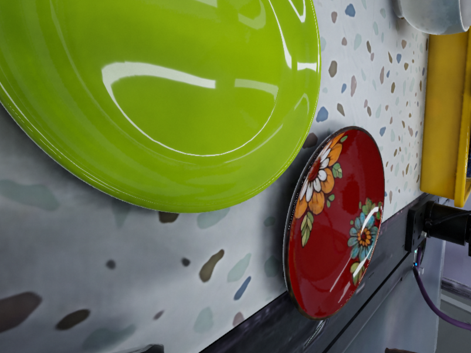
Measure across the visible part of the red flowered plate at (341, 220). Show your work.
Physical size ≈ 15.4 cm
Opposite edges: (309, 319), (357, 126)
Apparent size = sqrt((357 - 309)^2 + (319 - 126)^2) = 199 px
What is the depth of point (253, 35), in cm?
13.1
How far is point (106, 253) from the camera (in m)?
0.096
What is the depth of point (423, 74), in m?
0.391
